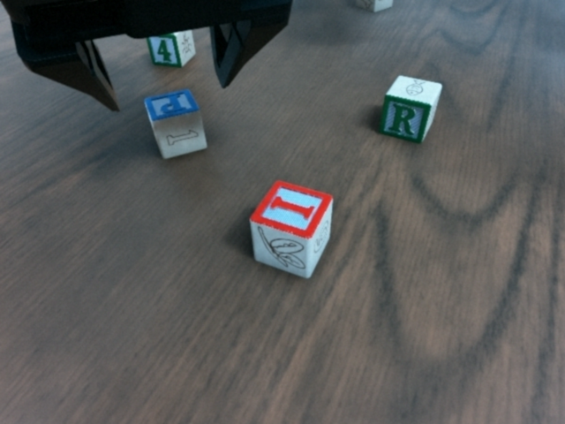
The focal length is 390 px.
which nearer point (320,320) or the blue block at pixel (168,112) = point (320,320)
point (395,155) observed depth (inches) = 10.2
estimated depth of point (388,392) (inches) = 6.0
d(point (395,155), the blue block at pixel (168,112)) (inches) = 5.9
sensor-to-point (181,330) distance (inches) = 6.9
